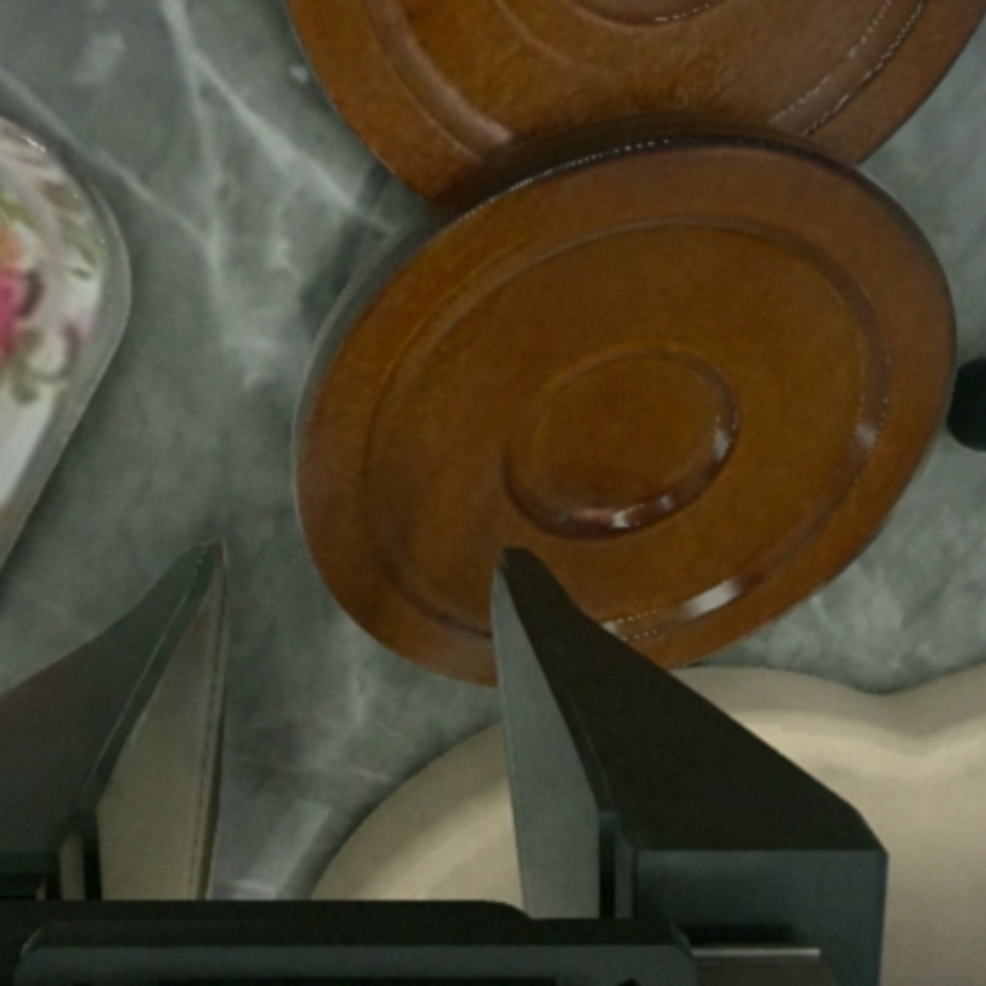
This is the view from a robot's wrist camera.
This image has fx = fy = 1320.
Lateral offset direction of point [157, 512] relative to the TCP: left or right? Left, no doubt.
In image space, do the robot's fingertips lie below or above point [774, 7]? The robot's fingertips appear below point [774, 7] in the shot.
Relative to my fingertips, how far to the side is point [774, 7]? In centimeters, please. Estimate: 6.1 centimeters to the right.
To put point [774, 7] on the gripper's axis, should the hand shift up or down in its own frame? Move the gripper up.
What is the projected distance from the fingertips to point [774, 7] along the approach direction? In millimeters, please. That'd be 32 millimeters.
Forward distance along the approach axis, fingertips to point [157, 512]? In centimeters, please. It's 4.6 centimeters.
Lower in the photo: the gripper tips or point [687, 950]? Point [687, 950] is lower in the photo.
